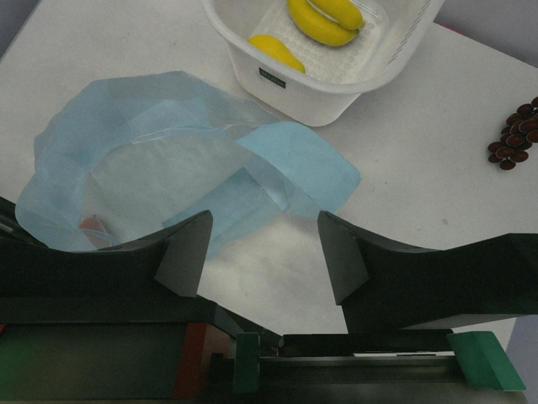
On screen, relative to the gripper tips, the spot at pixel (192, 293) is lower.
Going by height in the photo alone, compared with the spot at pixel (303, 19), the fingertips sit lower.
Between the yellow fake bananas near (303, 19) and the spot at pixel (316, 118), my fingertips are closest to the spot at pixel (316, 118).
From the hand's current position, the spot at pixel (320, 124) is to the right.
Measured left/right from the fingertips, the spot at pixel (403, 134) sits 27.2 cm right.
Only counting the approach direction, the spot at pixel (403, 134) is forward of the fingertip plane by 26.0 cm.
